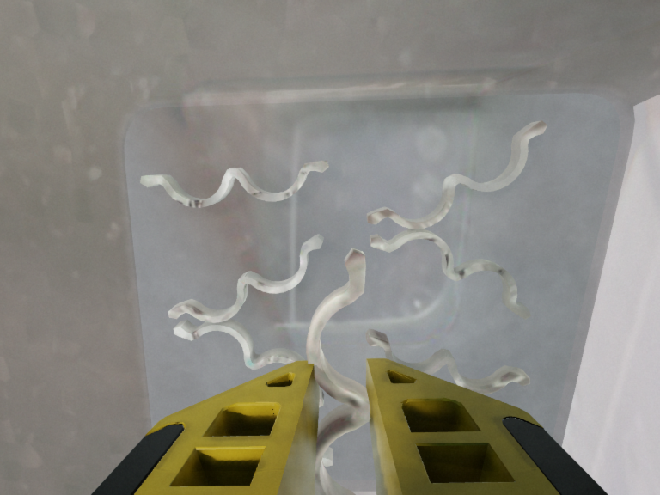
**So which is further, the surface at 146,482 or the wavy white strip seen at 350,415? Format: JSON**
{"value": "wavy white strip seen at 350,415"}

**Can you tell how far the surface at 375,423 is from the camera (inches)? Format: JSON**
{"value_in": 3.0}

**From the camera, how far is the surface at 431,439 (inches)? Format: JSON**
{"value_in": 2.2}

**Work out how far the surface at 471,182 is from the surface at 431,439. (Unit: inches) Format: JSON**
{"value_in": 4.4}

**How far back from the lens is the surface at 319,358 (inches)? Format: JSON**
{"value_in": 3.4}

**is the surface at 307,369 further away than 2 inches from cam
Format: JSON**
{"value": true}

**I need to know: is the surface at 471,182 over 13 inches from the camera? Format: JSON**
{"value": false}

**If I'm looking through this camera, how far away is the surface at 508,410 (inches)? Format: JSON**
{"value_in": 2.5}

